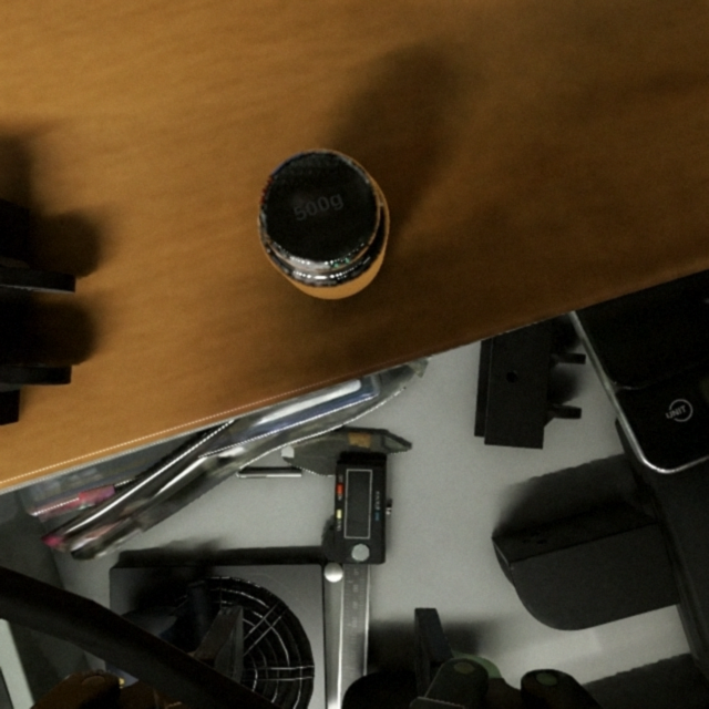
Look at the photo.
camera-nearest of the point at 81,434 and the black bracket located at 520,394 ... The point at 81,434
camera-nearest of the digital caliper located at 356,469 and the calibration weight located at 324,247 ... The calibration weight
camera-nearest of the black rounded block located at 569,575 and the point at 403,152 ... The point at 403,152
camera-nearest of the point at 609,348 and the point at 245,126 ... The point at 245,126
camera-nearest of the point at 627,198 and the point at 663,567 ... The point at 627,198
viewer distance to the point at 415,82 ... 21.8 cm
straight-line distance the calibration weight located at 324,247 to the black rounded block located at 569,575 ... 24.9 cm
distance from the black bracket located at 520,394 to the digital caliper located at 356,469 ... 10.1 cm
